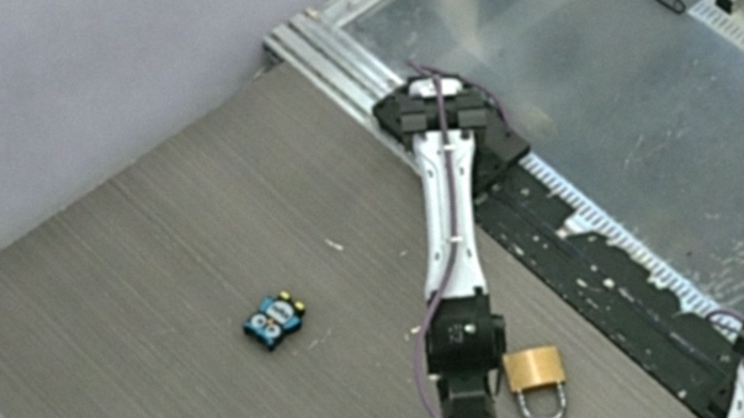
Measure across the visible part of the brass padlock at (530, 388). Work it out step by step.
Real size ≈ 6.5 cm
Edges: (512, 394), (565, 379)
Size in pixels = √((565 - 512)² + (394 - 379)²) = 55 px
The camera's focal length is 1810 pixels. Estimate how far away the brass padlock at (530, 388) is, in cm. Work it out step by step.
Depth = focal length · real size / size in pixels = 1810 · 6.5 / 55 = 213.9 cm
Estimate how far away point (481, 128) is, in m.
1.95
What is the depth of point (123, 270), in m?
2.27
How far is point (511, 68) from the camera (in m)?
2.50
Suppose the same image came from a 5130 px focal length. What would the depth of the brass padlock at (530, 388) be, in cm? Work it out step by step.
Depth = focal length · real size / size in pixels = 5130 · 6.5 / 55 = 606.3 cm
